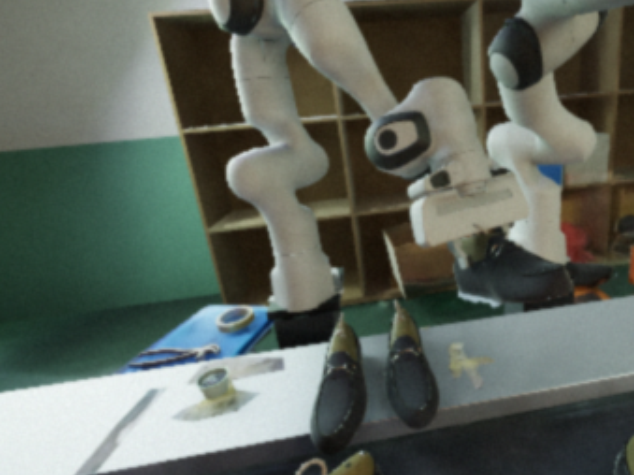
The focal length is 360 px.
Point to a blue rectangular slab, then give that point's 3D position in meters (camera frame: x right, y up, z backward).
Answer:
(204, 335), at (-0.253, -0.249, -1.111)

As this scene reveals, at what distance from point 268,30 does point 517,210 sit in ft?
1.842

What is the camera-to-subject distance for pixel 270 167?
2.609ft

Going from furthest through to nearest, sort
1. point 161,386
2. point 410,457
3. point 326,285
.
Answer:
1. point 326,285
2. point 161,386
3. point 410,457

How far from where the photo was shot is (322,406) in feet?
1.924

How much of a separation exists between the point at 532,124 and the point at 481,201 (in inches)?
12.55

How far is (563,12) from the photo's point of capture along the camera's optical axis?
39.2 centimetres

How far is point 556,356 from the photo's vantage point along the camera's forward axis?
23.03 inches

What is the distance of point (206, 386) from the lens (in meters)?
0.740

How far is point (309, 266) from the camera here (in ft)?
2.982

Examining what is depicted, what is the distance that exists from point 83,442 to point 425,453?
0.540 m

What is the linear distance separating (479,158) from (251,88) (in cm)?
50.5

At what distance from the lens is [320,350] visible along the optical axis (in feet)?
2.588

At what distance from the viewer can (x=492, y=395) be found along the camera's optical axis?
55.5cm

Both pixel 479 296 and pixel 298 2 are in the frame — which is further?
pixel 298 2

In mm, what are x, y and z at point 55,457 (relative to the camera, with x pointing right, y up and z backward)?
(-359, -323, -717)

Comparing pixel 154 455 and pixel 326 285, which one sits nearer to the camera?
pixel 154 455

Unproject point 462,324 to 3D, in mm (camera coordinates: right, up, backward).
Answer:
(328, -186, -742)
